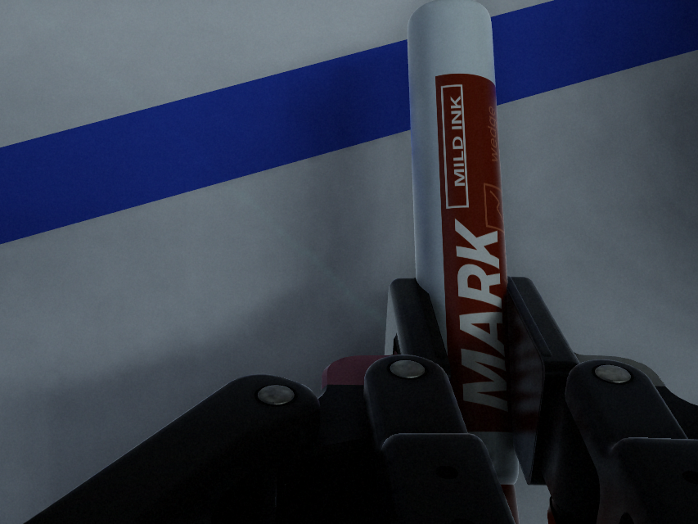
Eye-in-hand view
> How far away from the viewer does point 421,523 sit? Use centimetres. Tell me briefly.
The distance from the camera to point 421,523 is 8.9 cm.
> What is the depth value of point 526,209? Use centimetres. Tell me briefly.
In camera coordinates, point 526,209 has a depth of 20.5 cm.
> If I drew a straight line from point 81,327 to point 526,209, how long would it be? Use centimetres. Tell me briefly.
The distance of point 81,327 from point 526,209 is about 10.2 cm.
